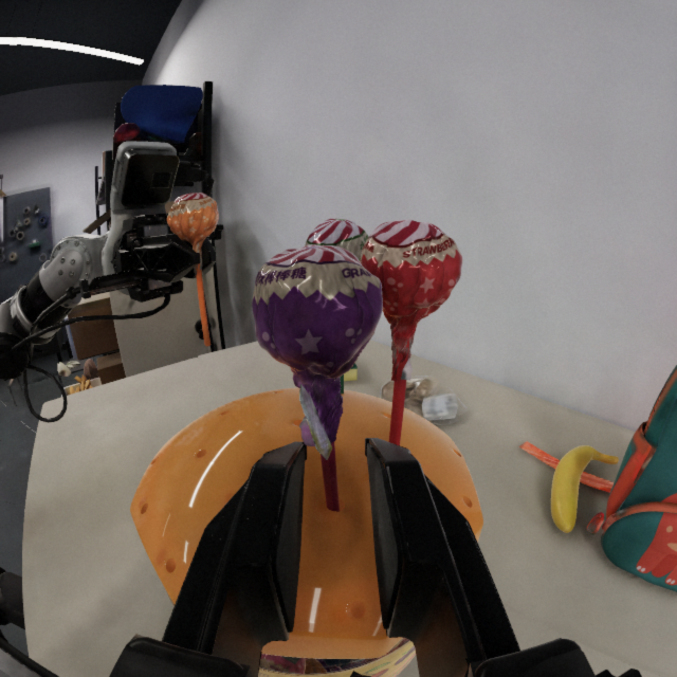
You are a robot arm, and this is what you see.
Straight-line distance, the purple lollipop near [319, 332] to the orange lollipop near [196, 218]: 5.2 in.
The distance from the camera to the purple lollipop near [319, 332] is 2.3 in.
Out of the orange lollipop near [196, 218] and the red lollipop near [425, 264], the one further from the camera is the orange lollipop.
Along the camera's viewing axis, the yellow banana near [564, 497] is 11.1 in out.
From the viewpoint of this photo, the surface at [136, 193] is 7.7 in away.
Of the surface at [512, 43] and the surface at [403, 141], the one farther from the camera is the surface at [403, 141].
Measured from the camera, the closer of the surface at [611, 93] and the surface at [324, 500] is the surface at [324, 500].
